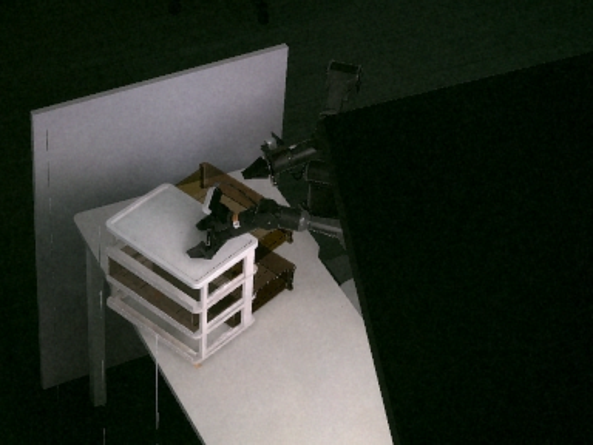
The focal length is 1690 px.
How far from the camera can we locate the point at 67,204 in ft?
16.079

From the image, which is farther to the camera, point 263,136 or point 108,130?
point 263,136

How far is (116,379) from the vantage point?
17.571 feet

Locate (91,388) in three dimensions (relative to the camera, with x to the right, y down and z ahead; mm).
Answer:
(-633, 514, 5228)

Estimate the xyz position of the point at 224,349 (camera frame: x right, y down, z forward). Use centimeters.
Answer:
(-18.9, 33.5, 443.5)

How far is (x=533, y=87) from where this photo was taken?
3.255 meters

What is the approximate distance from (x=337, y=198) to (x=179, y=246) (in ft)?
3.957

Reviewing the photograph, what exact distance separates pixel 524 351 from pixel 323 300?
1.589 m

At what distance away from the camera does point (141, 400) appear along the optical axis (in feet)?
17.364

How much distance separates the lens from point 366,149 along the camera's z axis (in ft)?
10.180

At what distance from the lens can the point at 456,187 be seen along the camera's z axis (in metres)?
3.058

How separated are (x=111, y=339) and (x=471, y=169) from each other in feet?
8.057

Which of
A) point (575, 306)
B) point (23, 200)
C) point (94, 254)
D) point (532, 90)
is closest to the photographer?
point (575, 306)

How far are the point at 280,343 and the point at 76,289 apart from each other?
912 mm

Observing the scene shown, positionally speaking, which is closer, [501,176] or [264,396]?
[501,176]

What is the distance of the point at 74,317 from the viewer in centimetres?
518.5

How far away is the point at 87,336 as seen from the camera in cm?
525.9

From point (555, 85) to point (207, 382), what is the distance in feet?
4.815

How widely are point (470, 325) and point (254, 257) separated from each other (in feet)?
4.436

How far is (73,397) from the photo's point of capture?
17.339 feet

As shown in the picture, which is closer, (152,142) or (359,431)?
(359,431)

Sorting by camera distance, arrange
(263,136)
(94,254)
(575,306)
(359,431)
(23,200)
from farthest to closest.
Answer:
(23,200) > (263,136) > (94,254) > (359,431) > (575,306)

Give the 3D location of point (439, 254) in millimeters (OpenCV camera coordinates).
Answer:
(260, 58, 3069)
